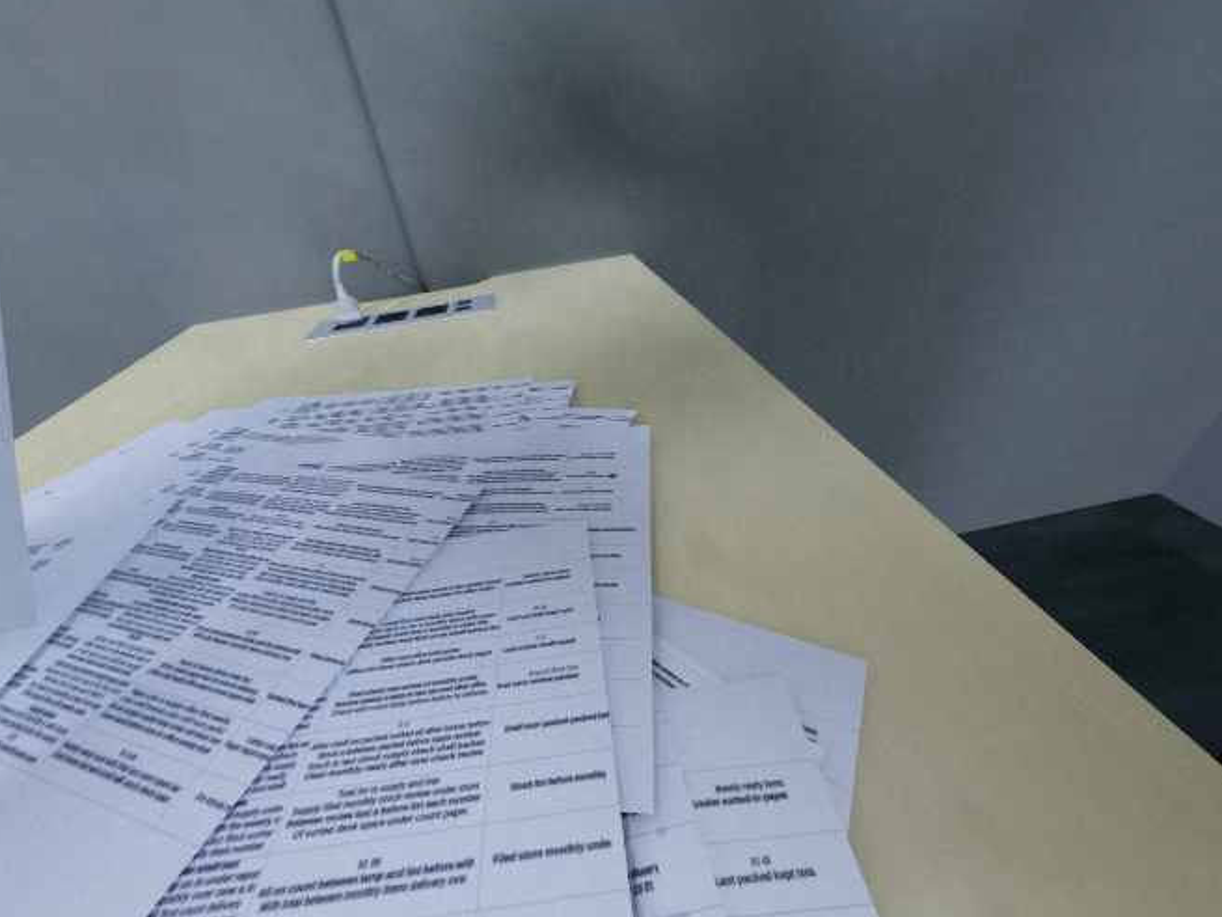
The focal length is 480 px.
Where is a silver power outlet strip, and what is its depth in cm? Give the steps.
Location: (379, 319)
Opposite edges: (311, 331), (495, 300)
Span in pixels = √((495 - 311)² + (331 - 300)²) = 187 px
Actual span ≈ 21.2 cm
Depth = focal length × actual span / span in pixels = 480 × 21.2 / 187 = 54.4 cm
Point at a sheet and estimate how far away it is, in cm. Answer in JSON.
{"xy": [820, 698], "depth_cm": 15.3}
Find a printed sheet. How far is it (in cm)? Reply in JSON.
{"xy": [58, 882], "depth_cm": 12.5}
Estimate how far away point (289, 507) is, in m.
0.250
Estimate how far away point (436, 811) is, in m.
0.129
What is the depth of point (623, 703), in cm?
15.1
